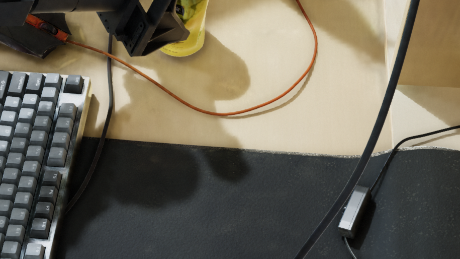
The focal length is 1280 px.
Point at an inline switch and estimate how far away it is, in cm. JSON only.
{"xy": [353, 216], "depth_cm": 132.6}
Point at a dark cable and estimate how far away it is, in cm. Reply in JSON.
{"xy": [108, 62], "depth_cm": 146.1}
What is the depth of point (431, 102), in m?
1.43
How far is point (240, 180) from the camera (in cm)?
137.5
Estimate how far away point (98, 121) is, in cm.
141.7
